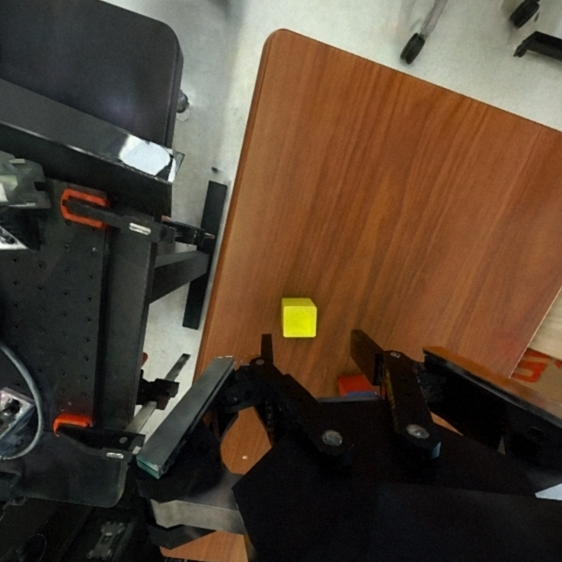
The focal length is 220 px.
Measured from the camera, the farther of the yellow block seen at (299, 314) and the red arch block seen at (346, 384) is the red arch block.
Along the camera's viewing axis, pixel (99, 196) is 224 mm out.
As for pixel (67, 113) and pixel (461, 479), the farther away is pixel (67, 113).
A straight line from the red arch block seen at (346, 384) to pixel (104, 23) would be 405 mm long.
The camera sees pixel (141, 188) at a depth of 227 mm.
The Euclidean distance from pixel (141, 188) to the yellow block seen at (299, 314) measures 200 mm.
